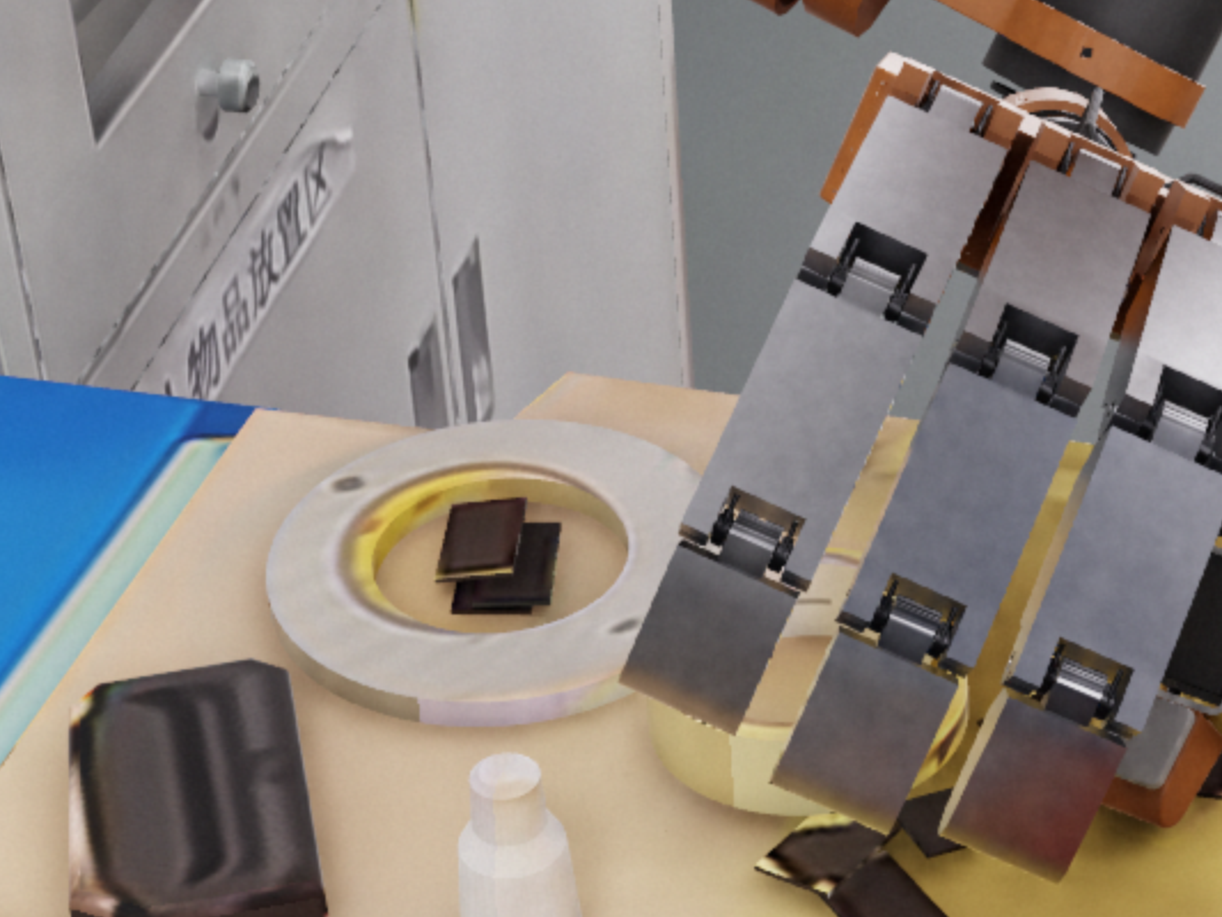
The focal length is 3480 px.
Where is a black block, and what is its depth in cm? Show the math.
Location: (159, 863)
Endpoints: (68, 833), (309, 794)
Size in pixels = √((309 − 68)² + (833 − 794)²) = 244 px
Physical size ≈ 6.3 cm
Depth = focal length × physical size ÷ size in pixels = 3480 × 6.3 ÷ 244 = 89.9 cm
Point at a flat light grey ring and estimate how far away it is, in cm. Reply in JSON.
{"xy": [551, 461], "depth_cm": 106.1}
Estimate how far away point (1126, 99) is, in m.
1.10
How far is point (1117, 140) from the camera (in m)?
1.01
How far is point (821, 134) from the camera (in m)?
2.79
